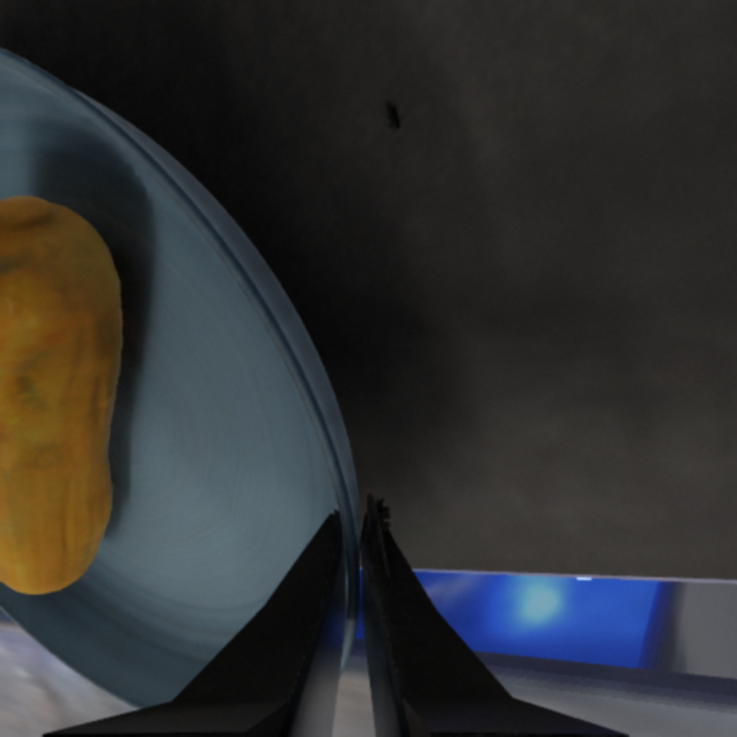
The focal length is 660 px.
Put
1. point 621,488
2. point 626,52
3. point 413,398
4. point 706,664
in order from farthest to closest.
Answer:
point 706,664 > point 413,398 > point 621,488 > point 626,52

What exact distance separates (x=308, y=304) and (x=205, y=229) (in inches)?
3.00

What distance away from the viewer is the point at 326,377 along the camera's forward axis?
132 mm

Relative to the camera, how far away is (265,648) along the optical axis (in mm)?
99

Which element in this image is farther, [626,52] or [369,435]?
[369,435]

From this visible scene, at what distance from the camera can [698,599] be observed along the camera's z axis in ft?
1.509

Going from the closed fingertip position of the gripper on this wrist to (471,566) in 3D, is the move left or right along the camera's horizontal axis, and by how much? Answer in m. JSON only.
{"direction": "right", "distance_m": 0.034}

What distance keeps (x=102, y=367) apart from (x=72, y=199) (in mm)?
42

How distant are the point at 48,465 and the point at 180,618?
0.082m

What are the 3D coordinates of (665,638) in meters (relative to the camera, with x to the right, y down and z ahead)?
(0.178, 0.162, 0.395)

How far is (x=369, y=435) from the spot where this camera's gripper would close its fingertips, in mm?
51

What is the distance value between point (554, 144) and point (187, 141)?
0.103 m

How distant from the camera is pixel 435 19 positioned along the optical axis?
0.139m

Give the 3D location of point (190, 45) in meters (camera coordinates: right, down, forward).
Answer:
(-0.046, -0.084, 0.172)

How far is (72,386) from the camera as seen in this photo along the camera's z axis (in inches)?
6.01

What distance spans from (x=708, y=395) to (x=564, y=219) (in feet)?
0.161

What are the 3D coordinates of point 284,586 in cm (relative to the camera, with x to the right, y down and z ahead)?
(-1.5, 3.8, 11.5)

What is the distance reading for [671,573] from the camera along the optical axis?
0.537 feet

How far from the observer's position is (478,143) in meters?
0.145

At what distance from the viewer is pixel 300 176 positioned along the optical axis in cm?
17.1

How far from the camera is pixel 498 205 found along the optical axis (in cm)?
14.8

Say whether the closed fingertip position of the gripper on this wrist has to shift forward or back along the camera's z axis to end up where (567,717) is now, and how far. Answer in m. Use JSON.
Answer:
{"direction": "back", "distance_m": 0.069}

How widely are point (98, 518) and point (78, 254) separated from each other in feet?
0.295

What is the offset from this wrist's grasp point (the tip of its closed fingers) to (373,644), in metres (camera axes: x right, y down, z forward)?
(0.004, 0.012, -0.032)

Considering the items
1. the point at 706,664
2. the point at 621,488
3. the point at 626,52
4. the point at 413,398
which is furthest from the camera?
the point at 706,664

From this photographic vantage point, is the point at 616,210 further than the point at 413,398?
No

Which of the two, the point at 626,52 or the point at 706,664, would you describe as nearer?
the point at 626,52
